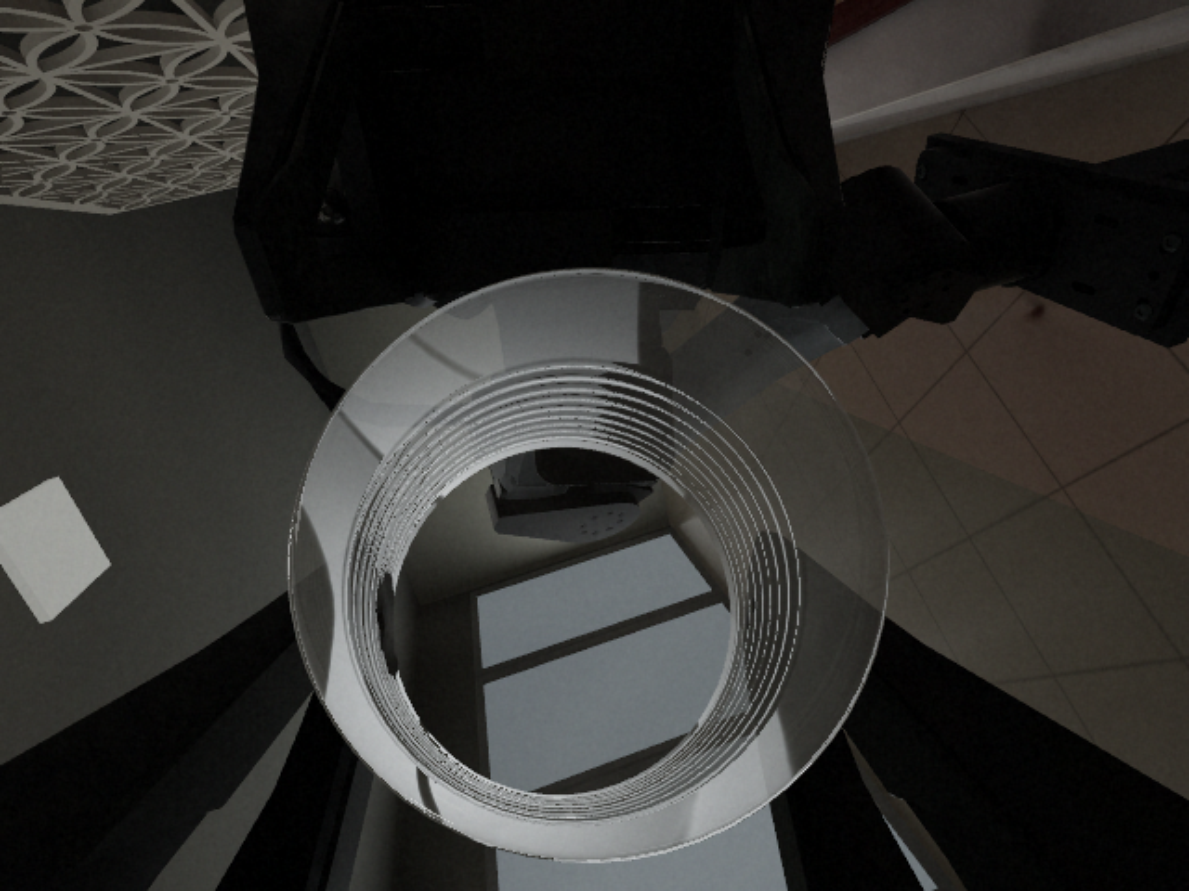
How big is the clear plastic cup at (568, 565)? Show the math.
Real size ~ 4.3 cm
Endpoints: (288, 565), (889, 565)
Size in pixels = 889 - 288 = 601 px
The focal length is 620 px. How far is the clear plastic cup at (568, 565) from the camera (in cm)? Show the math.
Distance = focal length * real size / size in pixels = 620 * 4.3 / 601 = 4.4 cm
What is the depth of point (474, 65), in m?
0.149
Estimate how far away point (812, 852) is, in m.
0.080
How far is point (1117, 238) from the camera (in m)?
0.343
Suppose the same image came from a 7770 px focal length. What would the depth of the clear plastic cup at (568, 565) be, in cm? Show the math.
Distance = focal length * real size / size in pixels = 7770 * 4.3 / 601 = 55.6 cm
